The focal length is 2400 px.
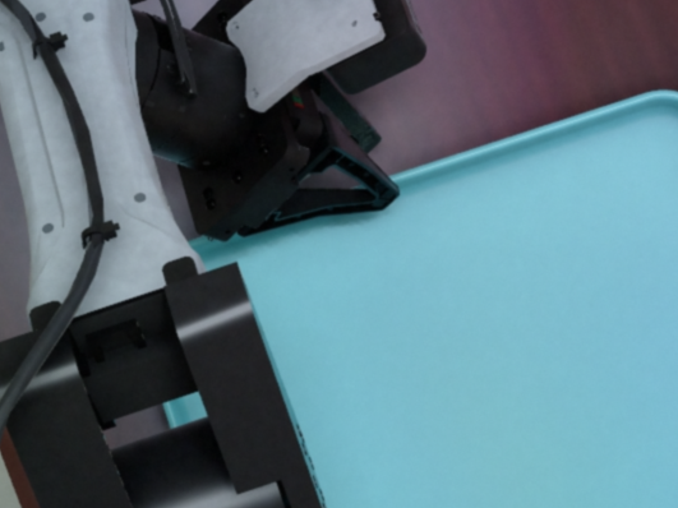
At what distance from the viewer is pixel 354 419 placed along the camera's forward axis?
3.775 ft

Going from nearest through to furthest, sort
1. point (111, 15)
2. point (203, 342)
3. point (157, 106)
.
point (203, 342) → point (111, 15) → point (157, 106)

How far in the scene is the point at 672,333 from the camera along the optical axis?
45.34 inches

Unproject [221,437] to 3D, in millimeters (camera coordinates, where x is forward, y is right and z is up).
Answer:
(806, -40, -62)

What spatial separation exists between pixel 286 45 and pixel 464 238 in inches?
6.88

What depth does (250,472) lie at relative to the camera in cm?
81.3

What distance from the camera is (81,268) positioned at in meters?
0.806

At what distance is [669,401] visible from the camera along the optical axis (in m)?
1.150

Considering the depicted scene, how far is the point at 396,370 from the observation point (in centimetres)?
115.2

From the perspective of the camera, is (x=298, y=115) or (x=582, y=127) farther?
(x=582, y=127)

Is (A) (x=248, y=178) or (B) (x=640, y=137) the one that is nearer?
(A) (x=248, y=178)

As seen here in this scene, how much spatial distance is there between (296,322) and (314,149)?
0.428ft

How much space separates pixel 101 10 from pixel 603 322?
0.361 meters

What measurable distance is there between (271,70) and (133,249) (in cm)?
23.0

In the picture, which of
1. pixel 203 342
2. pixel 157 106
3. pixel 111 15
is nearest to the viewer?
pixel 203 342

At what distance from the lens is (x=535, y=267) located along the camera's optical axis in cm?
115.4

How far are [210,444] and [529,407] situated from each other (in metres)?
0.346

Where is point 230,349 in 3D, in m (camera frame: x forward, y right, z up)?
(0.792, -0.036, -0.031)

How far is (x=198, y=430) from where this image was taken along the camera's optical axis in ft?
2.756

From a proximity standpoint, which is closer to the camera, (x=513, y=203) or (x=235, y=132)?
(x=235, y=132)

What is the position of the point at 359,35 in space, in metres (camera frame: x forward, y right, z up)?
(1.011, 0.009, 0.092)

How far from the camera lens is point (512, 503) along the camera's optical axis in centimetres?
114.7

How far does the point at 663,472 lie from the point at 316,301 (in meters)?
0.185
